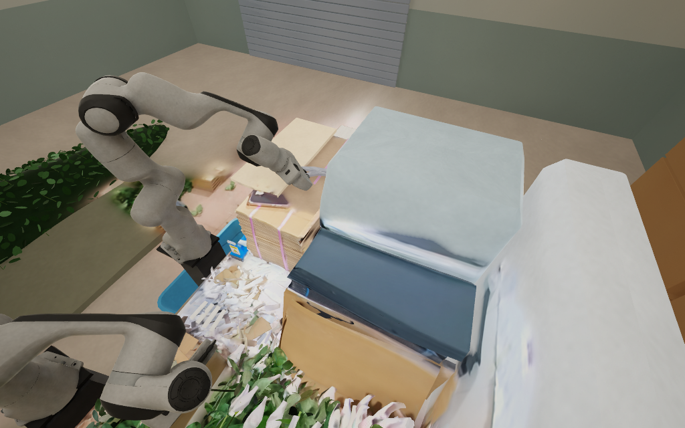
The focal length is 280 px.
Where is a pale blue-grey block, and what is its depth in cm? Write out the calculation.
Position in the image: (459, 180)
Endpoints: (326, 170), (522, 218)
Size in the image = √((522 − 326)² + (218 − 170)²) = 202 px
Actual size ≈ 52.7 cm
Depth = focal length × actual size / size in the image = 280 × 52.7 / 202 = 73.0 cm
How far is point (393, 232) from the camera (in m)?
0.847
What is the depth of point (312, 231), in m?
1.039
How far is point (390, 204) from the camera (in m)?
0.787
